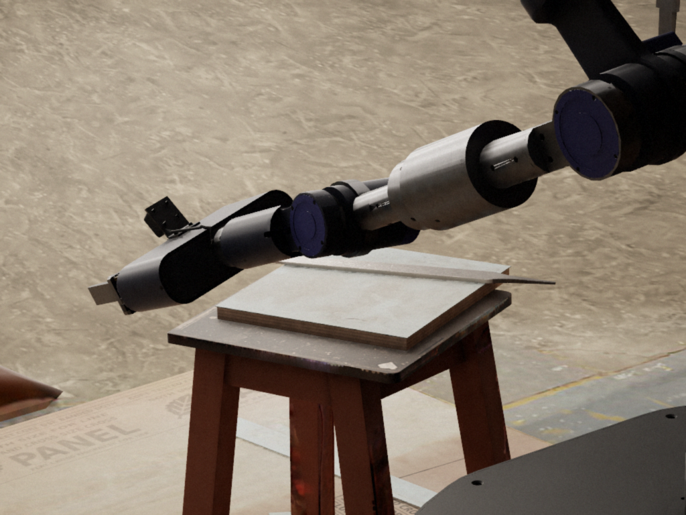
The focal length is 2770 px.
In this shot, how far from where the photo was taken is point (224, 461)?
314.6cm

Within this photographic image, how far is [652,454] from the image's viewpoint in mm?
2914

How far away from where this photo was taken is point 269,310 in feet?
10.197

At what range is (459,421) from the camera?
3.204 meters

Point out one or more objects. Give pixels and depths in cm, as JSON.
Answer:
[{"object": "grey steel flat file", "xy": [455, 272], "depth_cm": 320.4}, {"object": "brown wooden stool", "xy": [226, 361], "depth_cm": 309.9}, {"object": "small board", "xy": [394, 300], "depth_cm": 313.3}]

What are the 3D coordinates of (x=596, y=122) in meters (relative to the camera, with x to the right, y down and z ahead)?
(0.190, -0.101, 2.076)

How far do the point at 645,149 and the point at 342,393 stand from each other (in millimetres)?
987

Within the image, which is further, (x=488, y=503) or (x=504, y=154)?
(x=488, y=503)

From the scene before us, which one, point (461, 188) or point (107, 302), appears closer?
point (461, 188)

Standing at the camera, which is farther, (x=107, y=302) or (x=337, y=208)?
(x=107, y=302)

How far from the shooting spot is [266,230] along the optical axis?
7.812 feet

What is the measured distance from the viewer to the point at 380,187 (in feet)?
7.790

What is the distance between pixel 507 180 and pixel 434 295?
3.235ft

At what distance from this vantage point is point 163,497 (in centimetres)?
384.1

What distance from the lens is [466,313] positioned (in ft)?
10.288

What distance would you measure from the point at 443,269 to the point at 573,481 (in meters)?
0.441

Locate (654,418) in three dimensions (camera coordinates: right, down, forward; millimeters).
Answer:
(338, 175, 3007)

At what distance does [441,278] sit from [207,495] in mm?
367
